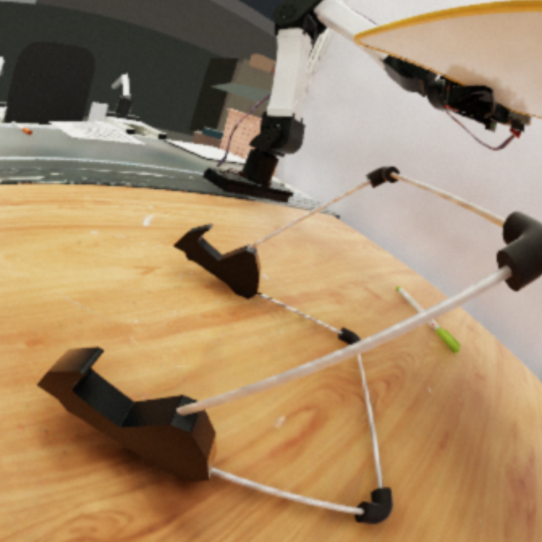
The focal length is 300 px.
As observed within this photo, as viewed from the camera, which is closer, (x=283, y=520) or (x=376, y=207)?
(x=283, y=520)

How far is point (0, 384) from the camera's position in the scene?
89 millimetres

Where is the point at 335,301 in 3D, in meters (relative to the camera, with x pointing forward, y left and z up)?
(0.311, -0.069, -0.032)

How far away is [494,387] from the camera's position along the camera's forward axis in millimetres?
303

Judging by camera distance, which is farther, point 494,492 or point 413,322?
point 494,492

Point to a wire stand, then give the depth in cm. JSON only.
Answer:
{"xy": [178, 424], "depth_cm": 8.3}

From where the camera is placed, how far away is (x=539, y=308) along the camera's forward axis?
478 mm

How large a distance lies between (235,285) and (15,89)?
169.7 centimetres

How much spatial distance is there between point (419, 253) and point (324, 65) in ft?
2.134

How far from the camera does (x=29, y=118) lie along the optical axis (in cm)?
105.2

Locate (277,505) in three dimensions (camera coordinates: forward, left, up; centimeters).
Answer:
(10.3, -0.6, -10.2)

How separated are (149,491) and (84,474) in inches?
1.05

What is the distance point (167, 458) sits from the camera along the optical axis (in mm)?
92

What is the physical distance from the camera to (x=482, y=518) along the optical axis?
120mm

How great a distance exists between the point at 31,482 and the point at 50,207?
26.3cm

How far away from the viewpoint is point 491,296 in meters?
0.562

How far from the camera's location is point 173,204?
372 mm

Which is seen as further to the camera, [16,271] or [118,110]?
[118,110]
